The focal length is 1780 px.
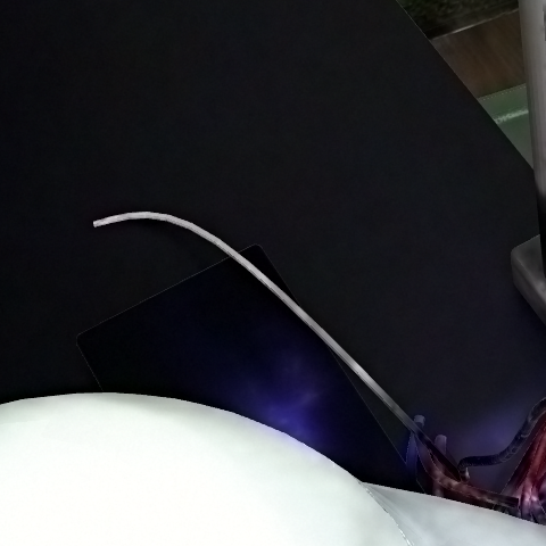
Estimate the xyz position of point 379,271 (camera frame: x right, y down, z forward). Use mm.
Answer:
(68, -1, 1140)

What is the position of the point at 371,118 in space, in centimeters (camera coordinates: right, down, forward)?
(6.7, -10.6, 121.5)

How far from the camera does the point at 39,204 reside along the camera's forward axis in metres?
1.22

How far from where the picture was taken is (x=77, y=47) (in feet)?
4.26

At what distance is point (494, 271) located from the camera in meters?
1.12

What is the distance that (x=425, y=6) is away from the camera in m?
2.20

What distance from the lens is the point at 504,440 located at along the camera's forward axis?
41.47 inches

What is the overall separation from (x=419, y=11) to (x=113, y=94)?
1.00 meters

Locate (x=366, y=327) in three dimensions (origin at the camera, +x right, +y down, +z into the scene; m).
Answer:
(0.059, 0.034, 1.117)

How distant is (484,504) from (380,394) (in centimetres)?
11.0

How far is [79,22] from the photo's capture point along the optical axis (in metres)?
1.31

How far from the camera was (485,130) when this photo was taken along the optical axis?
3.914 feet

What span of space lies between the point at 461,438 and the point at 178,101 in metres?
0.34

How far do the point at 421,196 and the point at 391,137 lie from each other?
0.06 metres

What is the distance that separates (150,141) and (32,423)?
3.135ft

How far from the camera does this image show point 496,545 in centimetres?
47.3

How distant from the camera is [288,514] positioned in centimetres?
29.2
